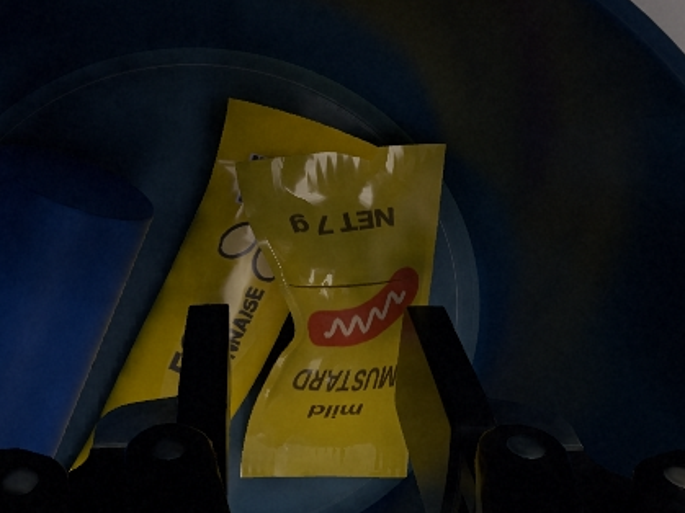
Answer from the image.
Find the depth of the blue cylinder at pixel [54, 303]. (Unit: millimeters) Leave out the unit.
Answer: 144
Say how far the blue cylinder at pixel [54, 303] is from the spot at [350, 286]. (Unit: millimeters) Leave out the unit.
Answer: 56
Let me know the depth of the mustard packet at pixel [313, 232]. (Unit: millimeters) Leave out the unit.
Answer: 165
What's the depth of the spot at [501, 294] in this frame in millimeters? Leave out the unit.
Answer: 178
Give an estimate of the distance between the spot at [317, 371] and the mustard packet at pixel [313, 232]. (Unit: millimeters) Leave out the unit.
Answer: 31
